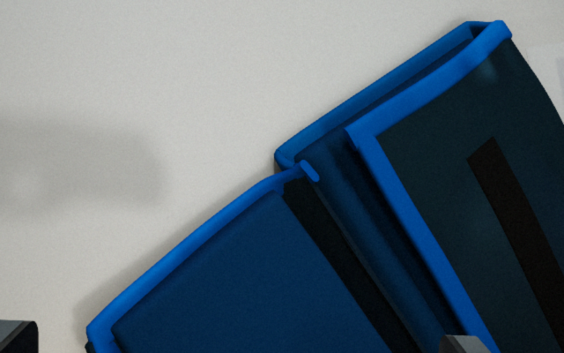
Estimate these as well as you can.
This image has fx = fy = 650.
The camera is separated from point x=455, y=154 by 33 centimetres.
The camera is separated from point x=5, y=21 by 27 centimetres.
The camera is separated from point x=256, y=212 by 29 centimetres.
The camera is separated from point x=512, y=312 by 34 centimetres.
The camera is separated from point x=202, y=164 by 30 centimetres.
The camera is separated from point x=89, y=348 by 25 centimetres.
